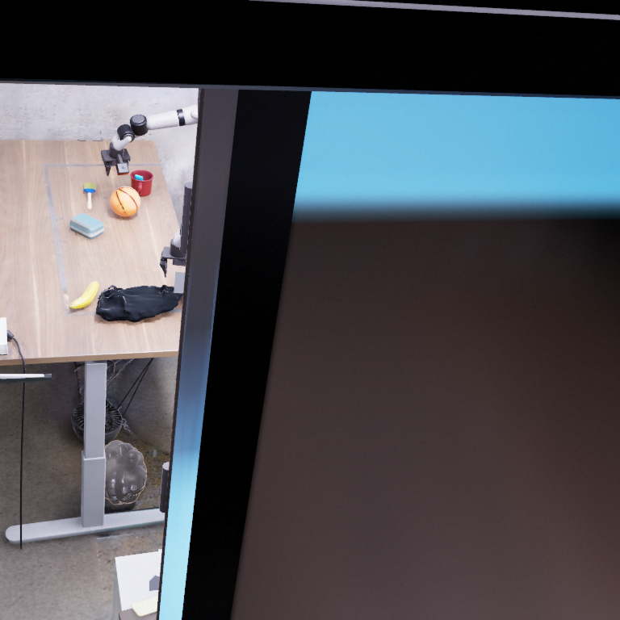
Would pixel column 75, row 224 be more than 250 cm from the camera in this shot? Answer yes or no.

yes

Checking: how far is the orange ball at pixel column 123, row 199 from my camera right now (centimeters)? Digits only.

377

Tell me how far it is between the teal case at pixel column 82, row 228 and pixel column 135, row 189. Answer in centimeters. Digits only.

38

The teal case at pixel column 82, row 228 — depth (centimeters)? Digits only.

367

Now find how far the orange ball at pixel column 123, row 199 is from pixel column 73, row 490. Answer in centimeters. Digits only.

115

Does pixel column 32, row 341 appear deeper in the image than pixel column 135, row 189? Answer yes or no.

no

How far away from the viewer does pixel column 82, row 375 sit (centimeters)? Digits only.

437

How far away does pixel column 73, row 490 sit from the point where this was shot (centimeters)? Digits only.

383

